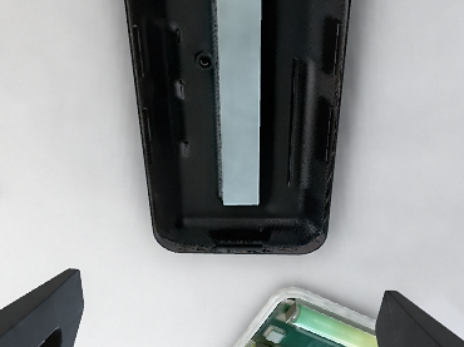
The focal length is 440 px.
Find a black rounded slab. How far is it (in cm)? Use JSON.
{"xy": [253, 3], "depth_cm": 11.7}
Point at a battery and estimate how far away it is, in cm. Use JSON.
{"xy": [354, 341], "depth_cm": 16.6}
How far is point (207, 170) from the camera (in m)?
0.145
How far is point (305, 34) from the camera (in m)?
0.123
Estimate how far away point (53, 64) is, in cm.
13.3
